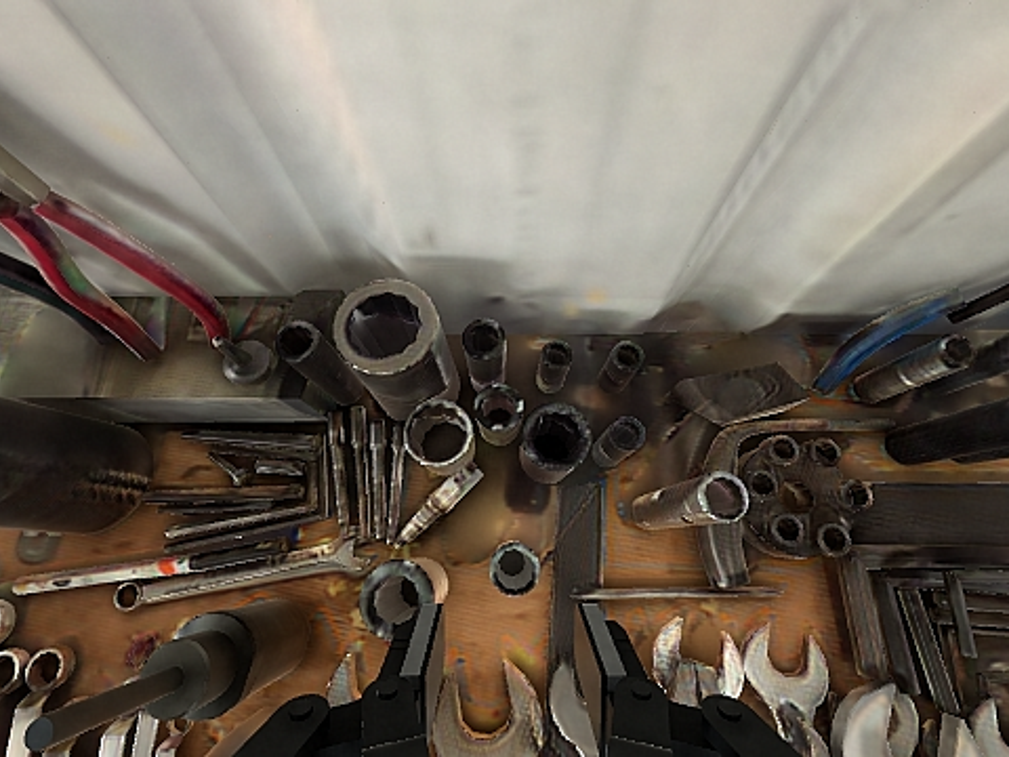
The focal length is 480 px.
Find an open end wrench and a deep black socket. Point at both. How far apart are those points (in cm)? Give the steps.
Open end wrench: at (791, 688), depth ≈ 22.8 cm
Deep black socket: at (995, 432), depth ≈ 21.1 cm
Offset in the image plane ≈ 14.8 cm
Depth offset = 22.8 − 21.1 = 1.7 cm
Straight-line distance = √(offset in the image plane² + depth offset²) = √(14.8² + 1.7²) = 14.9 cm
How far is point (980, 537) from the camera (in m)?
0.248
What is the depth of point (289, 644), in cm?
21.5
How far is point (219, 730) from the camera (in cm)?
23.0
